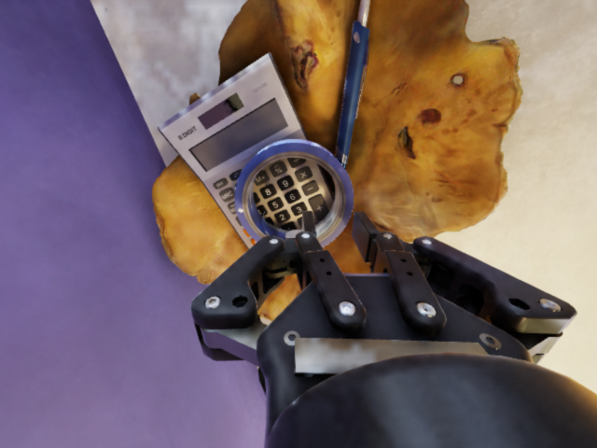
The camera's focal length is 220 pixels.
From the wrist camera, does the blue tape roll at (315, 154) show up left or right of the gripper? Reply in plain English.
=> I'd say left.
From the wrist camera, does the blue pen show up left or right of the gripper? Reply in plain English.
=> I'd say right.
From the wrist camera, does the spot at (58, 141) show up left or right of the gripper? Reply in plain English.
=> I'd say left.
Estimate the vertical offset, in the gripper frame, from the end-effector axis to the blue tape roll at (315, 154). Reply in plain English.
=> It's 0.050 metres up in the gripper's frame.
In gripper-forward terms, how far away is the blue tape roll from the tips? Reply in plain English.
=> 0.009 metres along the approach axis.
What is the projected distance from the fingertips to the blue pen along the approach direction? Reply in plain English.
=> It's 0.030 metres.
